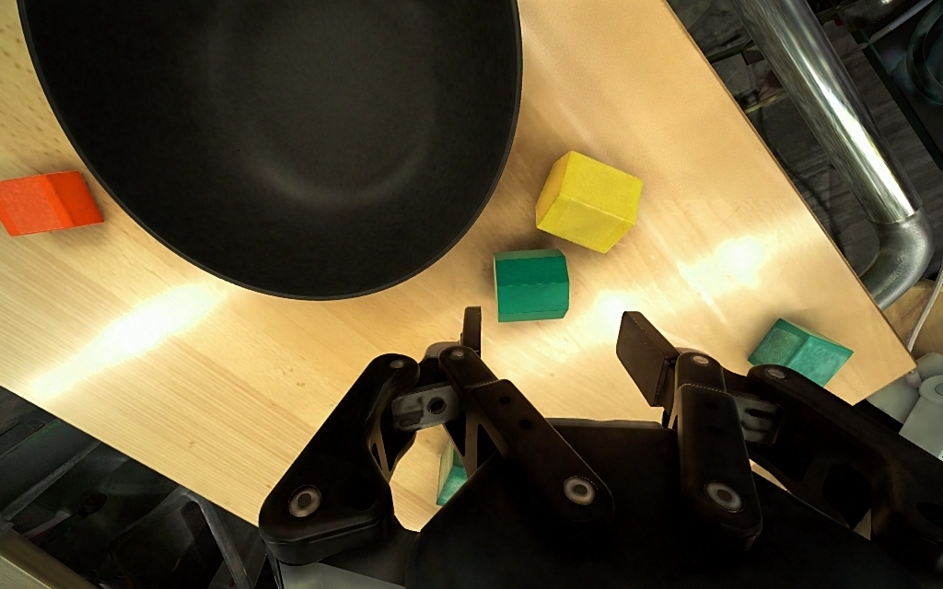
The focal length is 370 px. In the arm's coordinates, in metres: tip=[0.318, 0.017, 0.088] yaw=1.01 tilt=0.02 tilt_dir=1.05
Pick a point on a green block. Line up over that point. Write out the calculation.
Green block: at (533, 294)
Where the gripper would land: (537, 300)
Error right in the image ≈ -0.002 m
Error up in the image ≈ 0.003 m
Image right, in the arm's axes = (cos(yaw), sin(yaw)) = (cos(1.01), sin(1.01)) = (0.532, 0.847)
Image up, in the arm's axes = (-sin(yaw), cos(yaw)) = (-0.847, 0.532)
Move = error right × image right + error up × image up = -0.002 × (0.532, 0.847) + 0.003 × (-0.847, 0.532) = (-0.004, 0.000) m
New position = tip + move = (0.318, 0.017) + (-0.004, 0.000) = (0.314, 0.017) m
Length of the move = √((-0.004)² + 0.000²) = 0.004 m
Already lined up (within 0.02 m)? 0.004 < 0.02, so yes
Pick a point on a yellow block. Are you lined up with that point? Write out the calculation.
Yellow block: at (566, 208)
Where the gripper would land: (537, 300)
Error right in the image ≈ 0.011 m
Error up in the image ≈ 0.047 m
Image right, in the arm's axes = (cos(yaw), sin(yaw)) = (cos(1.01), sin(1.01)) = (0.532, 0.847)
Image up, in the arm's axes = (-sin(yaw), cos(yaw)) = (-0.847, 0.532)
Move = error right × image right + error up × image up = 0.011 × (0.532, 0.847) + 0.047 × (-0.847, 0.532) = (-0.034, 0.034) m
New position = tip + move = (0.318, 0.017) + (-0.034, 0.034) = (0.284, 0.051) m
Length of the move = √((-0.034)² + 0.034²) = 0.048 m
Lined up (within 0.02 m)? 0.048 ≥ 0.02, so no
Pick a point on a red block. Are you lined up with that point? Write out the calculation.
Red block: at (24, 208)
Where the gripper would land: (537, 300)
Error right in the image ≈ -0.267 m
Error up in the image ≈ 0.042 m
Image right, in the arm's axes = (cos(yaw), sin(yaw)) = (cos(1.01), sin(1.01)) = (0.532, 0.847)
Image up, in the arm's axes = (-sin(yaw), cos(yaw)) = (-0.847, 0.532)
Move = error right × image right + error up × image up = -0.267 × (0.532, 0.847) + 0.042 × (-0.847, 0.532) = (-0.178, -0.204) m
New position = tip + move = (0.318, 0.017) + (-0.178, -0.204) = (0.140, -0.187) m
Length of the move = √((-0.178)² + (-0.204)²) = 0.271 m
Lined up (within 0.02 m)? 0.271 ≥ 0.02, so no
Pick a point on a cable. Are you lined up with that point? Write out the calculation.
Cable: at (925, 307)
Where the gripper would land: (537, 300)
Error right in the image ≈ 0.375 m
Error up in the image ≈ -0.059 m
Image right, in the arm's axes = (cos(yaw), sin(yaw)) = (cos(1.01), sin(1.01)) = (0.532, 0.847)
Image up, in the arm's axes = (-sin(yaw), cos(yaw)) = (-0.847, 0.532)
Move = error right × image right + error up × image up = 0.375 × (0.532, 0.847) + (-0.059) × (-0.847, 0.532) = (0.249, 0.286) m
New position = tip + move = (0.318, 0.017) + (0.249, 0.286) = (0.567, 0.303) m
Length of the move = √(0.249² + 0.286²) = 0.379 m
Lined up (within 0.02 m)? 0.379 ≥ 0.02, so no
